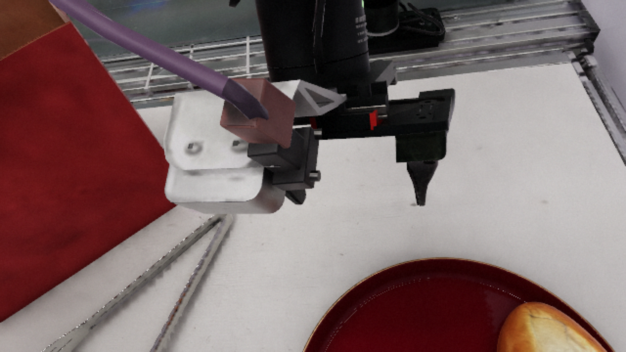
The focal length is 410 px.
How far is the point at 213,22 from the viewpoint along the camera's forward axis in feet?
2.441

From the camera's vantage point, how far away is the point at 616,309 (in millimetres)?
408

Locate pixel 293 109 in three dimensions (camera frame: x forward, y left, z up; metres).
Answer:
(0.139, 0.006, 0.023)

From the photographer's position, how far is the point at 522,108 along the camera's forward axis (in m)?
0.556

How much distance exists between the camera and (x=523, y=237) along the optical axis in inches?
18.10

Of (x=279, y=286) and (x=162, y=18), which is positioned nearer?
(x=279, y=286)

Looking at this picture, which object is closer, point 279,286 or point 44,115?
point 44,115

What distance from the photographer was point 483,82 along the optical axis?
1.932ft

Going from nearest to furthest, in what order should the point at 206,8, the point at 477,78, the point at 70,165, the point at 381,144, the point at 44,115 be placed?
the point at 44,115, the point at 70,165, the point at 381,144, the point at 477,78, the point at 206,8

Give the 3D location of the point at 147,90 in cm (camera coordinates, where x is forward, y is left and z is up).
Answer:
(68.1, 27.2, 14.1)

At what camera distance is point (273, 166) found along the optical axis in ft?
0.475

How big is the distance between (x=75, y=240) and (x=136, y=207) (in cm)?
7.3

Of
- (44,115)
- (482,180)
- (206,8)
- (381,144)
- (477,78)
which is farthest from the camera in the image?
(206,8)

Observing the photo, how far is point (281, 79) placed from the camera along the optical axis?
0.708 ft

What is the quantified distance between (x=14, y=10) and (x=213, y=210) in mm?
388

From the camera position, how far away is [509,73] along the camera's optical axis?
59.2 cm

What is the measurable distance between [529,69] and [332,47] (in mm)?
498

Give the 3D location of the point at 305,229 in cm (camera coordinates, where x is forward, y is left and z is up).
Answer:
(50.0, 0.9, -6.4)

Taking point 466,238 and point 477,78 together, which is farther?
point 477,78

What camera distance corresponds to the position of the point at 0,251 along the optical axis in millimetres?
423

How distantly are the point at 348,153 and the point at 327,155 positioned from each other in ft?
0.095

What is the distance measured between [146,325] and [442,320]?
320 mm

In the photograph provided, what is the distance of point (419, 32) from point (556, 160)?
0.914 ft
